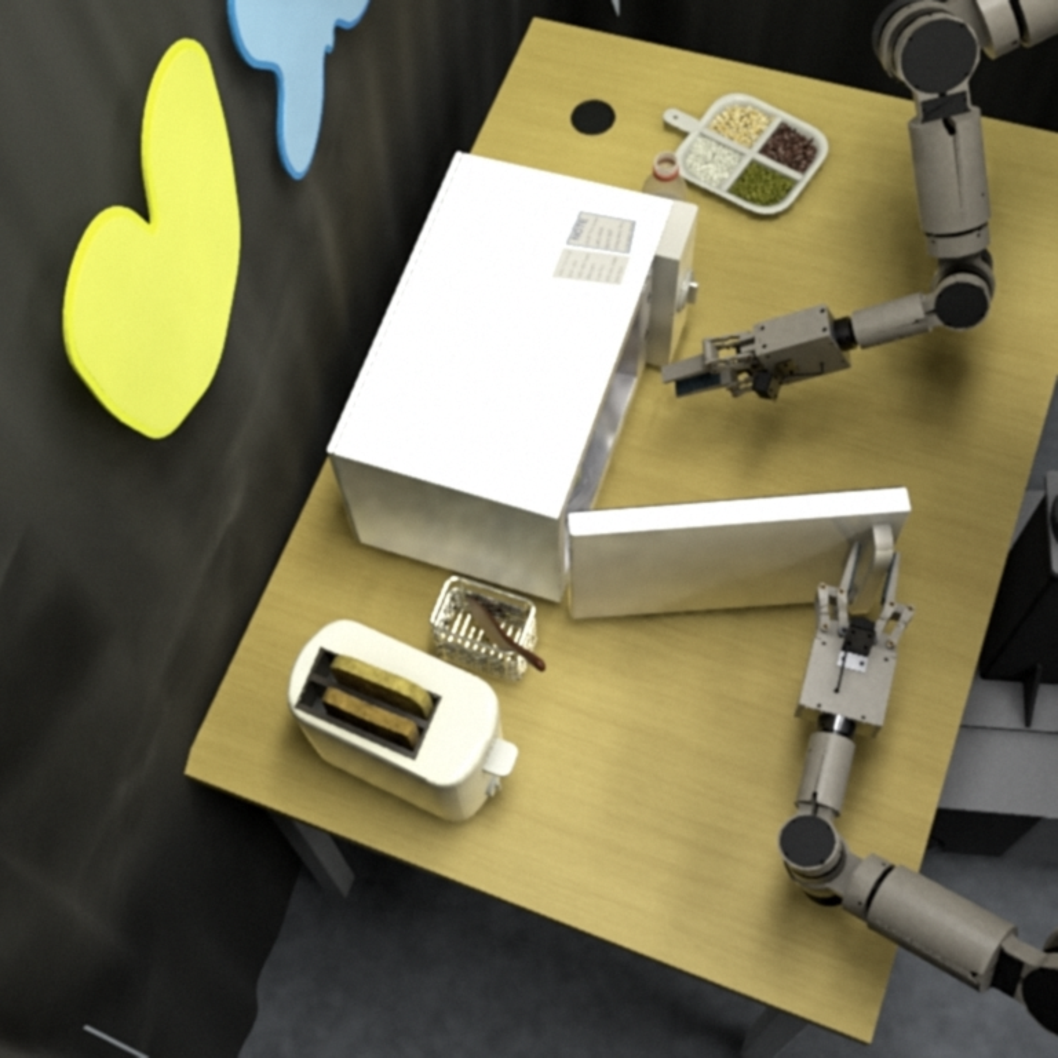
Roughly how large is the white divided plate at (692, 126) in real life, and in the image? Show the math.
True size ≈ 21.5 cm
Edge pixels: (665, 111), (808, 181)
Size in the image = √((808 − 665)² + (181 − 111)²) = 159 px
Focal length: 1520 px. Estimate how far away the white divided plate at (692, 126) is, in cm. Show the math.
Depth = focal length × true size / size in the image = 1520 × 21.5 / 159 = 205.5 cm
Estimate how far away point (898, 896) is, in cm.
141.7
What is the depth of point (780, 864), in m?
1.639
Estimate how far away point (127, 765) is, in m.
1.590
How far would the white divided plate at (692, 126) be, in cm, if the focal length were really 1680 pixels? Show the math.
Depth = focal length × true size / size in the image = 1680 × 21.5 / 159 = 227.2 cm
